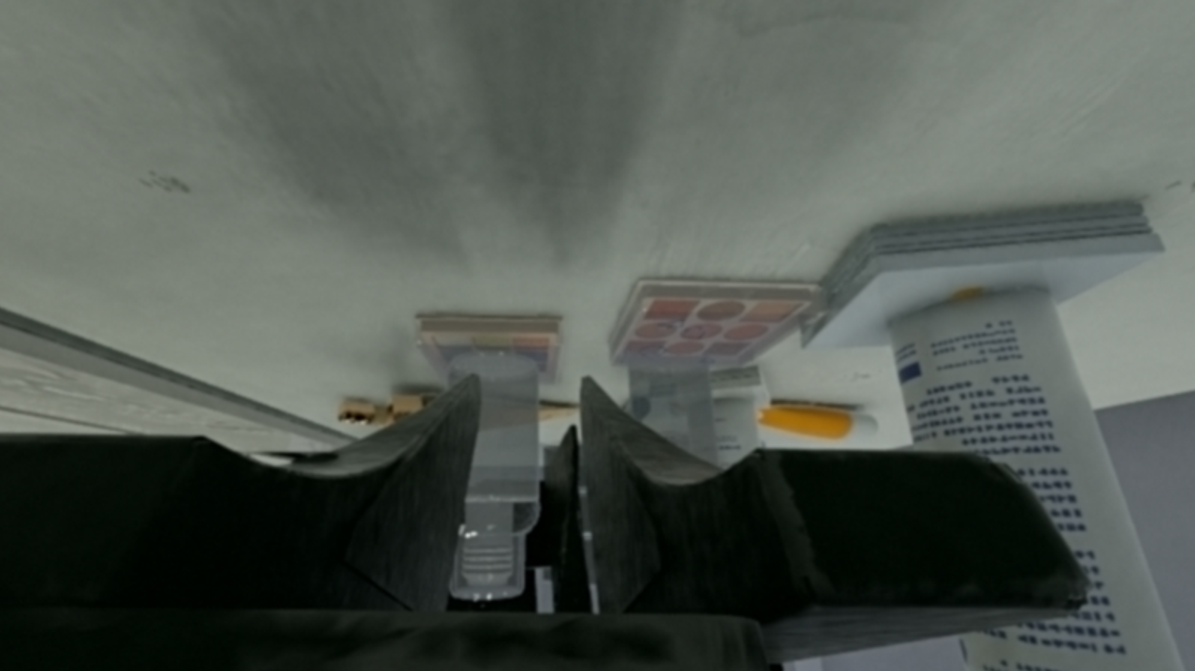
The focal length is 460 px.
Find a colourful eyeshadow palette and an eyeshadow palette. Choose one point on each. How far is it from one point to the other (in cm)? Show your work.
Colourful eyeshadow palette: pixel (476, 329), depth ≈ 20.7 cm
Eyeshadow palette: pixel (704, 311), depth ≈ 17.3 cm
Difference in the image plane ≈ 9.1 cm
Depth difference = 20.7 - 17.3 = 3.4 cm
Distance = √(difference in the image plane² + depth difference²) = √(9.1² + 3.4²) = 9.7 cm
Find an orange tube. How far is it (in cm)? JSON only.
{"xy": [826, 424], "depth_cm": 36.8}
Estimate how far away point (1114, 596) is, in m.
0.119
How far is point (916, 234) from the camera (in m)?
0.141
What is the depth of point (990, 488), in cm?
3.2
